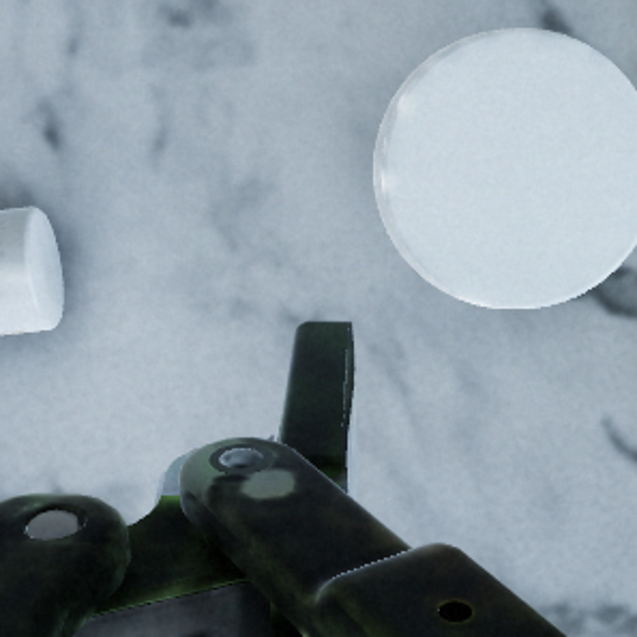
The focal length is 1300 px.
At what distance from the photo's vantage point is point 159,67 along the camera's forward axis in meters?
0.32

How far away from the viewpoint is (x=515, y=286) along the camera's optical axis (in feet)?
0.72

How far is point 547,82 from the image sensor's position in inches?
8.49

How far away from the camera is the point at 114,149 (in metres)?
0.32

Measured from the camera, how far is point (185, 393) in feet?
1.06

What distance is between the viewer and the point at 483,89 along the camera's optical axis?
217 millimetres

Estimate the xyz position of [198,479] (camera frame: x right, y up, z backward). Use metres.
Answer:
(-0.011, -0.014, -0.117)

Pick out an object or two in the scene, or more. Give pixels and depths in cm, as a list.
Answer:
- white tube [16,252]: 29.5 cm

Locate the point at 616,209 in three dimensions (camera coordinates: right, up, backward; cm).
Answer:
(5.0, 1.9, -21.7)

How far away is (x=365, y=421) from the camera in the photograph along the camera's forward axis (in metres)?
0.32

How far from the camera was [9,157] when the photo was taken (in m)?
0.32
